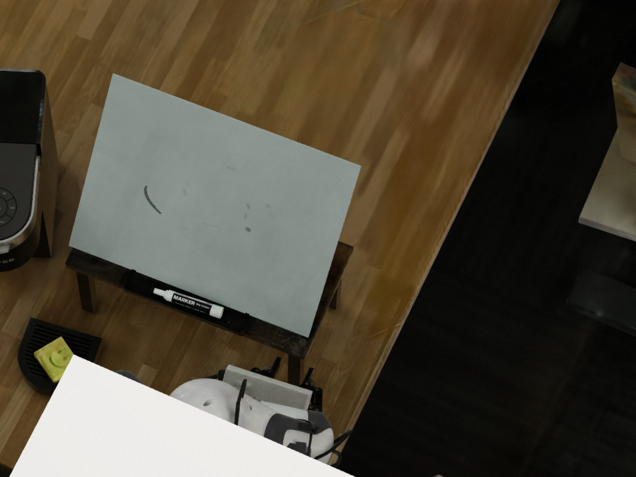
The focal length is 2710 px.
- Distance of the point at (75, 215) from the lens, in m?
- about 4.41 m
- If I'm looking through this camera, how far away is the coffee machine at (3, 225), in m?
- about 4.06 m
- Straight-line distance, the pen at (205, 306) to the whiteboard at (182, 163), in m?
- about 0.23 m
- Let me know the depth of the pen at (205, 306). In m, please.
- about 4.12 m
- Identify whichever of the whiteboard at (182, 163) and the point at (530, 377) lies farther from the camera.
- the point at (530, 377)
- Find the real distance, not the image one, between the point at (498, 47) and the coffee machine at (3, 225). In m, please.
- about 0.96 m
- Compute the depth of the point at (453, 141) in camera coordinates. In m, please.
- about 4.48 m
- Tell me if the point at (477, 66) is nearer to the camera than 9 m. Yes or no?
- yes
